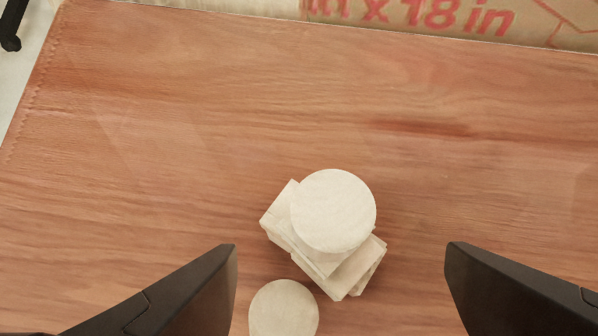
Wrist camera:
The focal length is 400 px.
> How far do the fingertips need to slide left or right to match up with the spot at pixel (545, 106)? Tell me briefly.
Around 16 centimeters to the right.
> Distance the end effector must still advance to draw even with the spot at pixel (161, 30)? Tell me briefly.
About 22 centimeters, forward only.
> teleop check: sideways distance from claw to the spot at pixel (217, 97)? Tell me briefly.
Looks like 7 centimeters to the left.
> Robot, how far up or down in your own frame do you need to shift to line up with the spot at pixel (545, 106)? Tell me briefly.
2 centimeters up in the tool frame.
